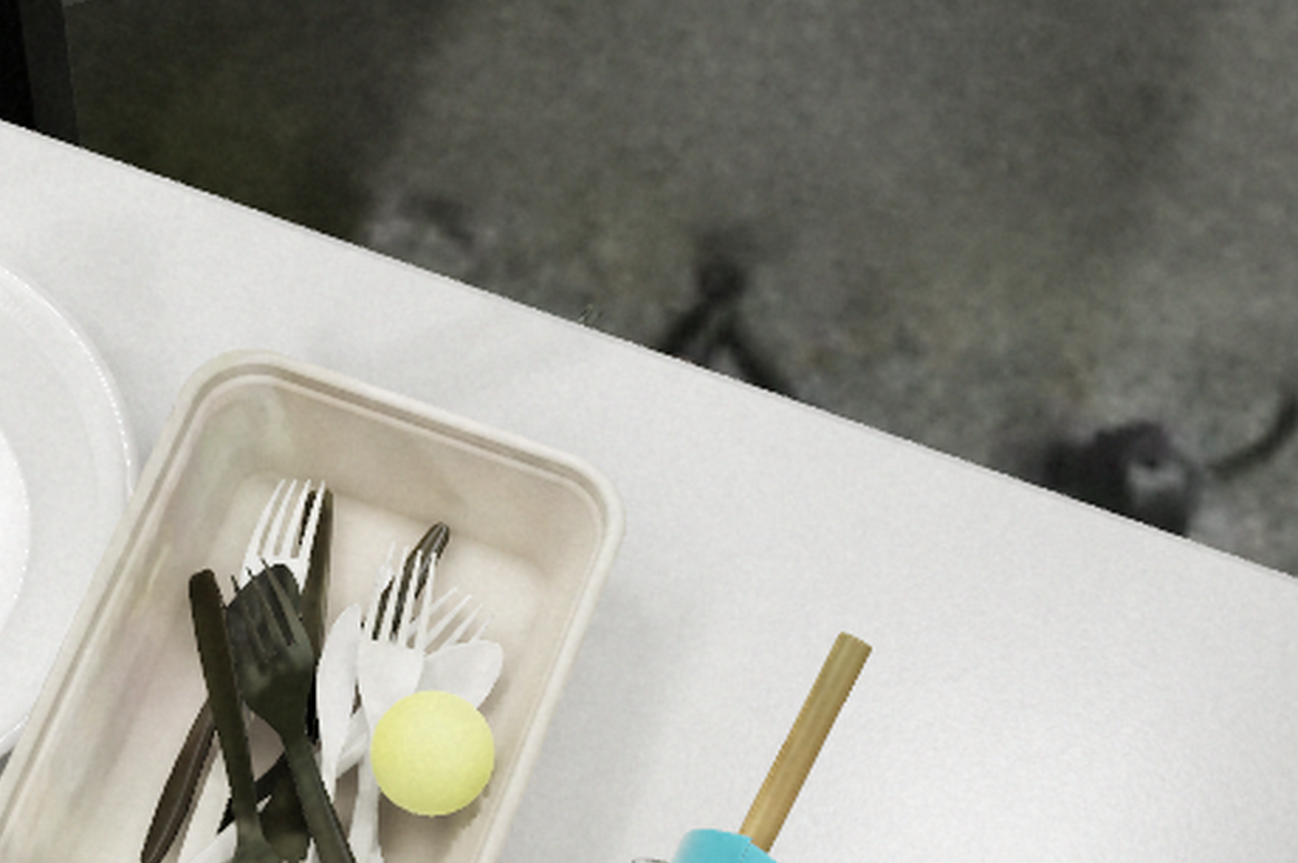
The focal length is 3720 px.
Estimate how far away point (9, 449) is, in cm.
127.3
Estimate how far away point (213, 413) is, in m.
1.243
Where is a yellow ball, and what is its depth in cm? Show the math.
Position in the image: (430, 748)
Edges: (431, 690), (431, 814)
Size in pixels = 814 - 690 = 124 px
True size ≈ 3.9 cm
Distance from the camera = focal length × true size / size in pixels = 3720 × 3.9 / 124 = 117.0 cm
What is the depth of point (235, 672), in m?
1.217
